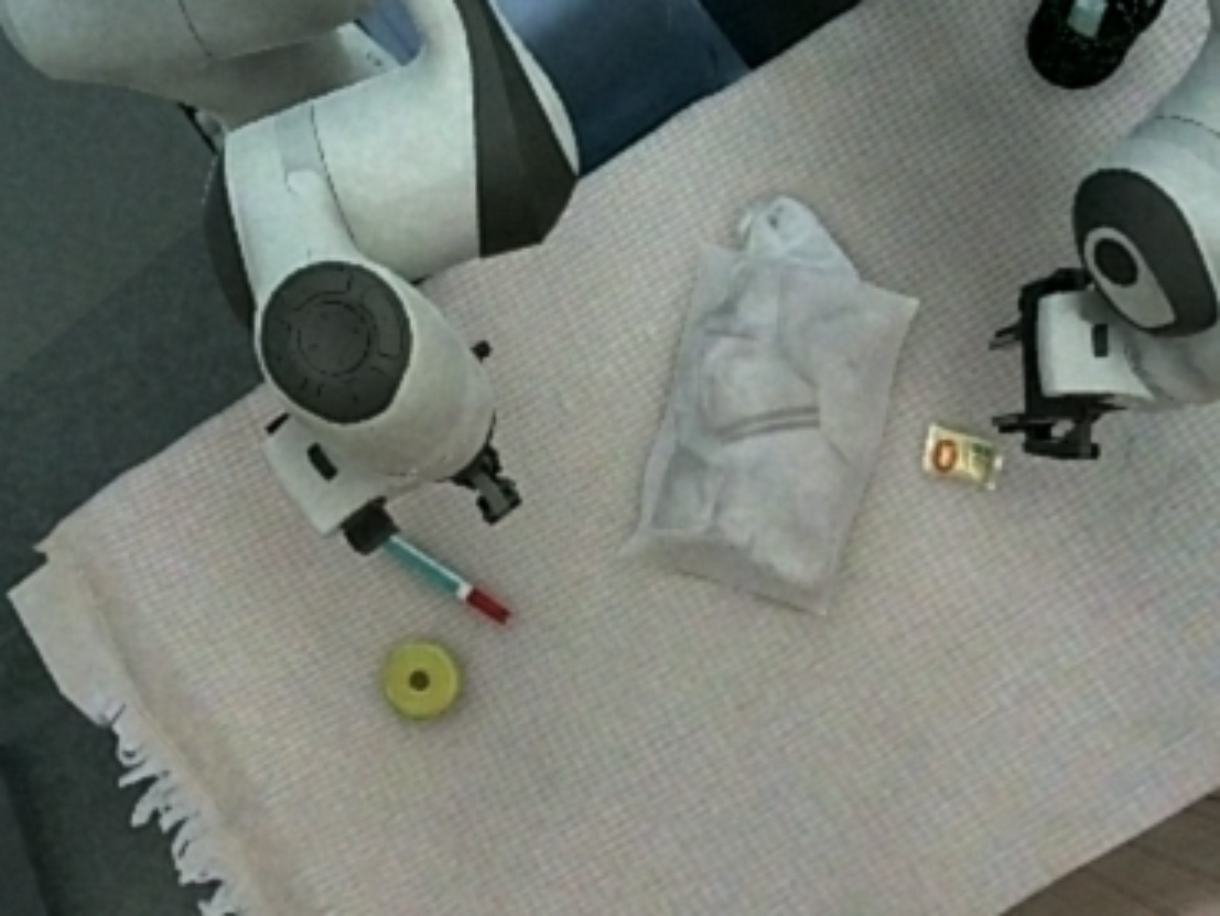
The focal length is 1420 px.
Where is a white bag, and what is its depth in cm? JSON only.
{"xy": [762, 514], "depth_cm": 116.1}
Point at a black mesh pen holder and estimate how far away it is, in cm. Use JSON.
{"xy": [1119, 31], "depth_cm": 118.9}
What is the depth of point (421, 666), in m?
1.232
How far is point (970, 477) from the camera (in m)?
1.198
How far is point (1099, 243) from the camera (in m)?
0.820
